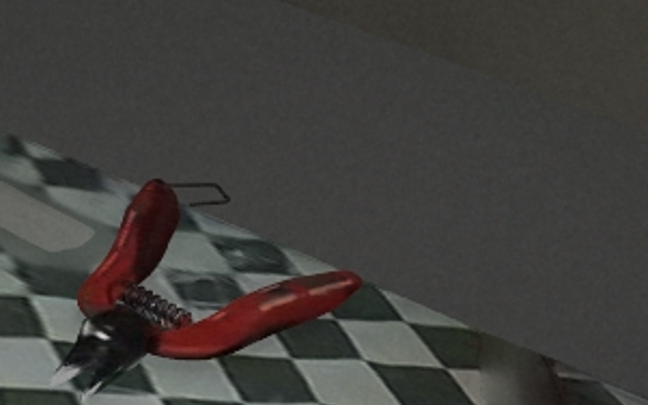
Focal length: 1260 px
Depth of the spot at pixel (194,343) from the viewer?

Around 518 mm.

More than 900 mm between the camera and the spot at pixel (246,302)?

No.

How far is the red handled pliers located at (240,326) from me, looking through this camera?

Around 532 mm.

Find out if the spot at pixel (104,287) is farther than 700 mm from the camera

No.

Camera-to-spot at pixel (145,291) range?

Around 547 mm.

